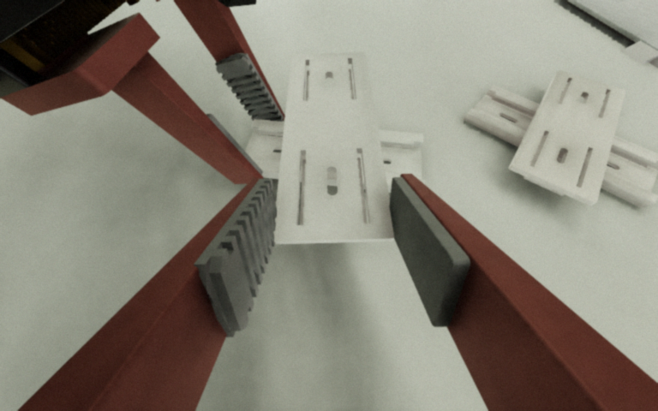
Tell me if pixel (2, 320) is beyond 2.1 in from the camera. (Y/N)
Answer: Y
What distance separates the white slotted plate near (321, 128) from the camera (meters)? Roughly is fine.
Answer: 0.10 m.
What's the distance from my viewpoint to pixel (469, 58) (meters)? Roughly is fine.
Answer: Its depth is about 0.20 m.
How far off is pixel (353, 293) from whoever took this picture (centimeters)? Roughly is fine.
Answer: Roughly 11 cm.
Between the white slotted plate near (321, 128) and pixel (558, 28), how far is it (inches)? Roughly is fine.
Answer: Around 11 in.
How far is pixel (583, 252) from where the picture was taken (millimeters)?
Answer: That's 115 mm.
